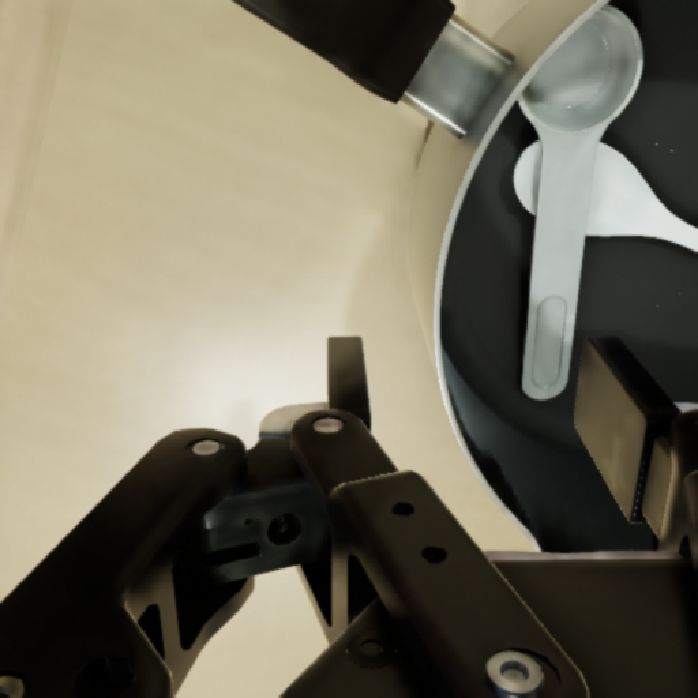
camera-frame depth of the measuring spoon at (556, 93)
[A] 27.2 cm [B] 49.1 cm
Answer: [A] 27.2 cm
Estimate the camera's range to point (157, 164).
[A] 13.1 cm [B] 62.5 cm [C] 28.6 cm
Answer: [C] 28.6 cm
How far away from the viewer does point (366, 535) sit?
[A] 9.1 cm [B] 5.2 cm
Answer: [A] 9.1 cm
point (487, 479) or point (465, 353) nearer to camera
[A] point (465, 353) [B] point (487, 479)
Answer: [B] point (487, 479)
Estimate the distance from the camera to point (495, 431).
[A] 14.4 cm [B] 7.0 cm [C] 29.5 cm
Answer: [C] 29.5 cm
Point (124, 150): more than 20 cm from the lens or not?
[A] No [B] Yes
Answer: [B] Yes
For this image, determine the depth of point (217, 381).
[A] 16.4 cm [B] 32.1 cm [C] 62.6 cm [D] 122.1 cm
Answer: [B] 32.1 cm
